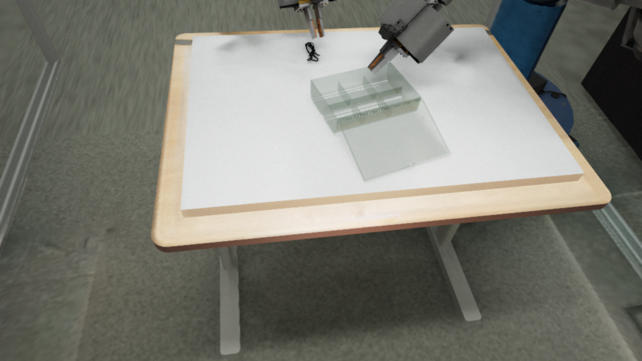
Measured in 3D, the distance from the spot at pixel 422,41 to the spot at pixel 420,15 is 2.2 in.
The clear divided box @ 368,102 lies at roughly 33.4 in from the camera.
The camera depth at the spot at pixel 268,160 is 29.3 in.
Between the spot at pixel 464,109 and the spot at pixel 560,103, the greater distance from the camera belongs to the spot at pixel 560,103.
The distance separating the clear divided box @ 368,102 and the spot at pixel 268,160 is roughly 9.7 in.
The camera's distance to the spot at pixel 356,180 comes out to 28.6 in.
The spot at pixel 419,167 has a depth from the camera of 29.8 in.
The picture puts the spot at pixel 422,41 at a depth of 30.8 in.
